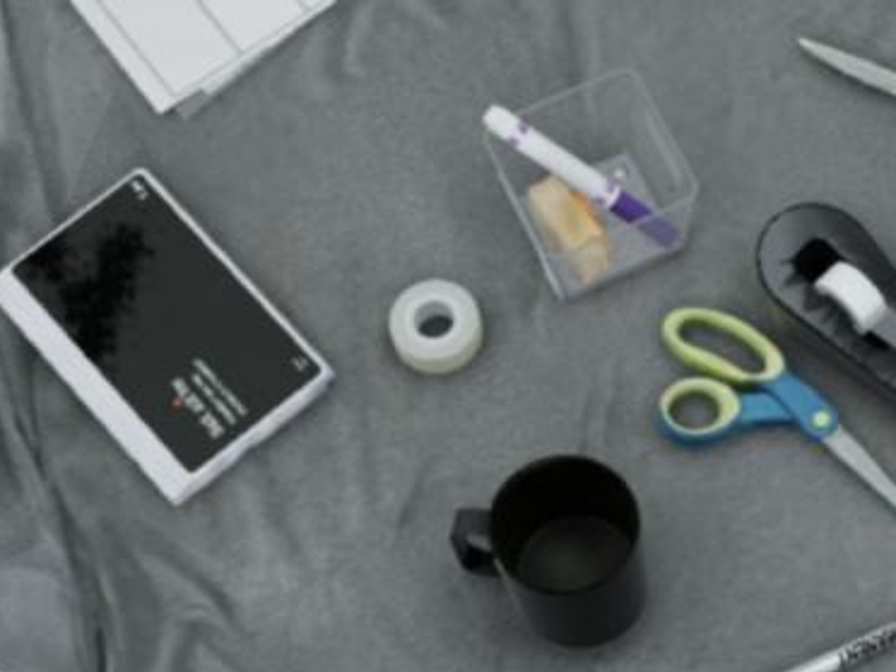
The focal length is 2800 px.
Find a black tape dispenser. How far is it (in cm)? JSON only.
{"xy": [849, 278], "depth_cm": 161.4}
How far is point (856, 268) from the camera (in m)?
1.628
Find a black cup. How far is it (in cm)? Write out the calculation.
Location: (540, 511)
Endpoints: (513, 602), (626, 481)
Apparent size = √((626 - 513)² + (602 - 481)²) = 166 px
True size ≈ 9.4 cm
Depth = focal length × true size / apparent size = 2800 × 9.4 / 166 = 158.6 cm
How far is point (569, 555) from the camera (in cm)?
159.1
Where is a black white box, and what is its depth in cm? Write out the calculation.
Location: (85, 297)
Endpoints: (82, 401), (236, 267)
Apparent size = √((236 - 82)² + (401 - 267)²) = 204 px
True size ≈ 12.3 cm
Depth = focal length × true size / apparent size = 2800 × 12.3 / 204 = 168.8 cm
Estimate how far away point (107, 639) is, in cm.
161.2
